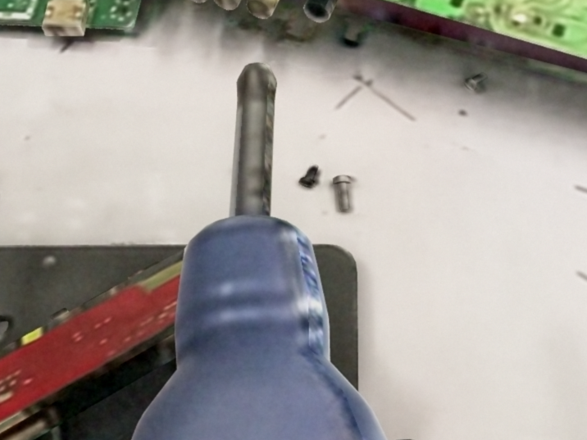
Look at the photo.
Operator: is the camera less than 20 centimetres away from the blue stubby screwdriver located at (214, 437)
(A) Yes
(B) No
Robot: A
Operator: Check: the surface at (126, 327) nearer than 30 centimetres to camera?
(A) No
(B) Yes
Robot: B
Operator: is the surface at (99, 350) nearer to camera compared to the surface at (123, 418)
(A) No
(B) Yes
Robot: B
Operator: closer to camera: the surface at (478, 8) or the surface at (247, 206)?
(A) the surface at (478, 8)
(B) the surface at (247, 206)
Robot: B
